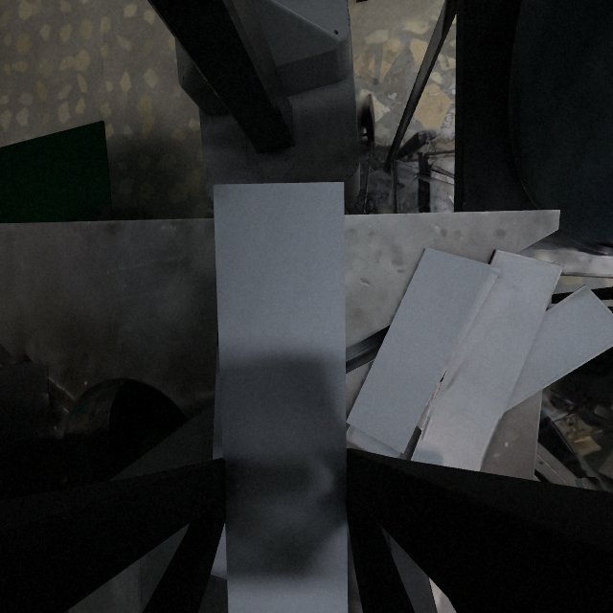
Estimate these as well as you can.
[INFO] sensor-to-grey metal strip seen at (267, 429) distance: 7.2 cm
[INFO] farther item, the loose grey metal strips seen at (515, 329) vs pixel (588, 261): Pixel (588, 261)
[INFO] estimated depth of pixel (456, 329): 21.1 cm
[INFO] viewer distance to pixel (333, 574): 7.4 cm
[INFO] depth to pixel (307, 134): 74.7 cm
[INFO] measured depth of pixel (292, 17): 57.0 cm
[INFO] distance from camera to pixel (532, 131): 26.6 cm
